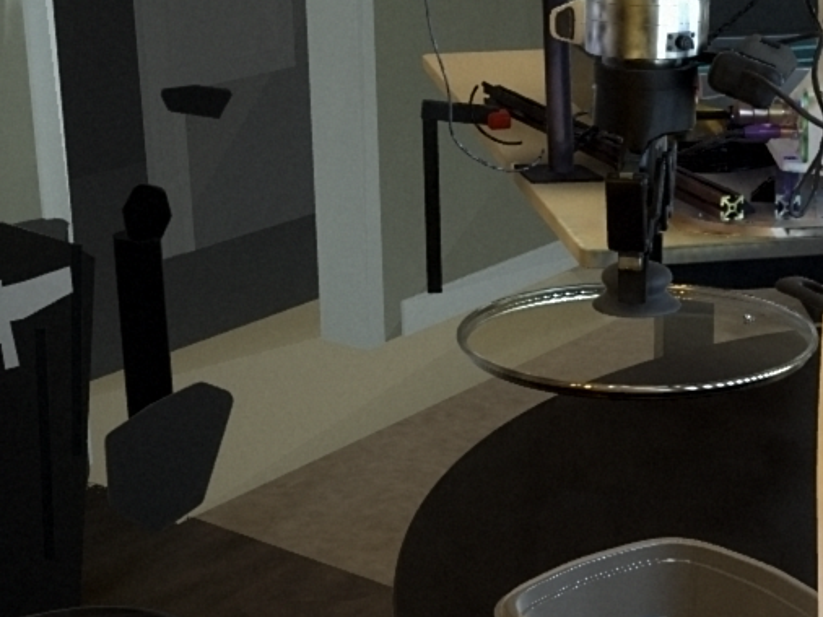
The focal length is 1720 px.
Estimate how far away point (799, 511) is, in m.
1.25
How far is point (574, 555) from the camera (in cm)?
119.0
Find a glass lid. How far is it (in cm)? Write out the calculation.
Position in the image: (613, 355)
Edge pixels: (457, 330), (816, 330)
Apparent size = 816 - 457 = 359 px
True size ≈ 26.8 cm
Depth = focal length · true size / apparent size = 1720 · 26.8 / 359 = 128.4 cm
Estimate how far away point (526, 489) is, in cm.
129.7
